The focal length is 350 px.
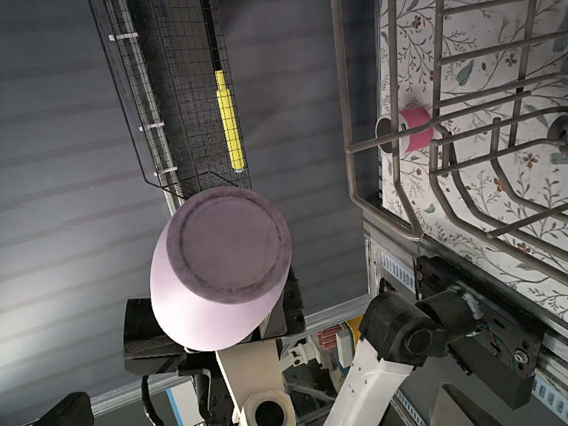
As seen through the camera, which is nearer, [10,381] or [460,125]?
[460,125]

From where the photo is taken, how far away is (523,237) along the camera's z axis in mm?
237

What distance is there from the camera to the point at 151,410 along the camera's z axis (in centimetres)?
31.8

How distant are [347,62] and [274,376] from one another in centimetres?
54.5

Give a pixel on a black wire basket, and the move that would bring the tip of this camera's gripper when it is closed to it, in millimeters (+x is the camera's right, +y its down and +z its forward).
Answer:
(180, 112), offset (-113, -167, 303)

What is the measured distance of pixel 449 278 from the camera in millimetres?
498

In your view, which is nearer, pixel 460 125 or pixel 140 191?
pixel 460 125

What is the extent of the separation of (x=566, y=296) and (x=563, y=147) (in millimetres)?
174

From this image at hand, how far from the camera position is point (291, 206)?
70.1 centimetres

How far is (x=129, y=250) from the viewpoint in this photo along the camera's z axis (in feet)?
2.04

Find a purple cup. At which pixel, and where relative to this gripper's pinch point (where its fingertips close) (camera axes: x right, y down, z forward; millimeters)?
[231, 251], offset (-17, -36, 51)

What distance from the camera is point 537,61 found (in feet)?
1.08

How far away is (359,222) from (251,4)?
0.47 m

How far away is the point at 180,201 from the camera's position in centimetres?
58.6

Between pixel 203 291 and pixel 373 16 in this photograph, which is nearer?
pixel 203 291

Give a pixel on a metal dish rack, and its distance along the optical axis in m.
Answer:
[561, 137], 0.296 m

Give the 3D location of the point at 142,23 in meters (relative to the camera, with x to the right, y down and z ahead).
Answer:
(-0.204, -0.273, 0.500)

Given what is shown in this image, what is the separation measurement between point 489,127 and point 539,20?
0.456 feet

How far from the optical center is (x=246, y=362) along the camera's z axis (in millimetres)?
282

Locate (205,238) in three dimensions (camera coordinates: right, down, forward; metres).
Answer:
(-0.033, 0.011, 0.146)
